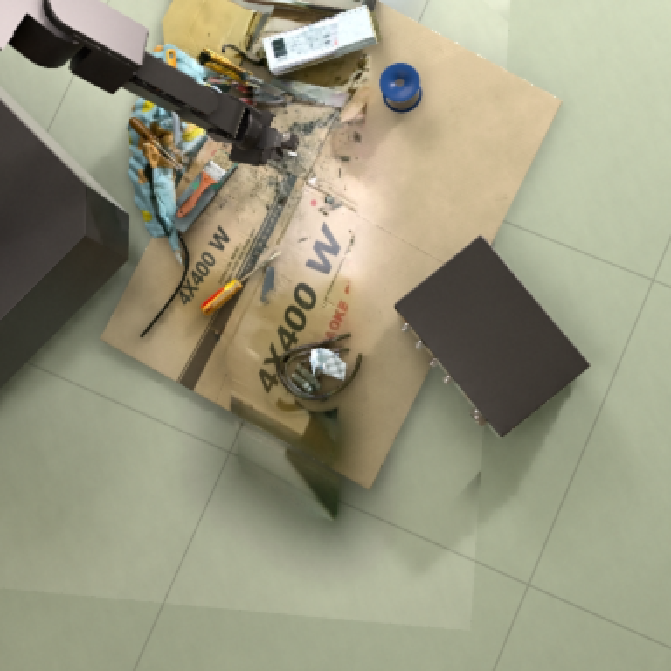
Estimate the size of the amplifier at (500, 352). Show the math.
Actual span ≈ 29.9 cm
Endpoints: (435, 272), (543, 405)
Span in pixels = √((543 − 435)² + (405 − 272)²) = 171 px
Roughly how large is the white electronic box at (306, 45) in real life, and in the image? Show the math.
Actual span ≈ 24.0 cm
Endpoints: (258, 61), (377, 22)
Span in pixels = √((377 − 258)² + (61 − 22)²) = 125 px
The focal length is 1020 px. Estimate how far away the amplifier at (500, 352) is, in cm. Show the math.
Depth = focal length × actual span ÷ span in pixels = 1020 × 29.9 ÷ 171 = 178.4 cm
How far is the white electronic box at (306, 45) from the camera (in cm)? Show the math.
Depth = focal length × actual span ÷ span in pixels = 1020 × 24.0 ÷ 125 = 195.8 cm
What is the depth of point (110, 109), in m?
2.01
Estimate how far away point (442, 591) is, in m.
1.84
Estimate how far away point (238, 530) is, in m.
1.88
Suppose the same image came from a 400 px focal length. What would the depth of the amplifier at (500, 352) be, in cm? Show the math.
Depth = focal length × actual span ÷ span in pixels = 400 × 29.9 ÷ 171 = 69.9 cm
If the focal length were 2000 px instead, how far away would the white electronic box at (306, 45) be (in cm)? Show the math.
Depth = focal length × actual span ÷ span in pixels = 2000 × 24.0 ÷ 125 = 384.0 cm
